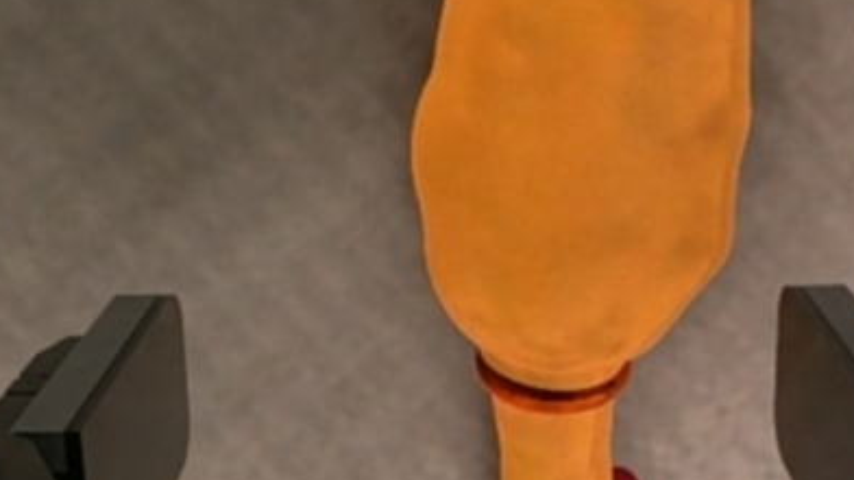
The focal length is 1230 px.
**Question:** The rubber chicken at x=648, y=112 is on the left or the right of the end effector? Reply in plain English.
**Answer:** For the rubber chicken at x=648, y=112, it's right.

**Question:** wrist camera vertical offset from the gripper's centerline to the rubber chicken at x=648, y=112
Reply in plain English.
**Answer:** Estimate: 2.9 centimeters up.

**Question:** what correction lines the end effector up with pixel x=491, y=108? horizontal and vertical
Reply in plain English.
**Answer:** Go 0.1 centimeters right and 2.8 centimeters up.

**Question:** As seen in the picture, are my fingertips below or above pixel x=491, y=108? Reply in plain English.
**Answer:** The fingertips appear below pixel x=491, y=108 in the picture.

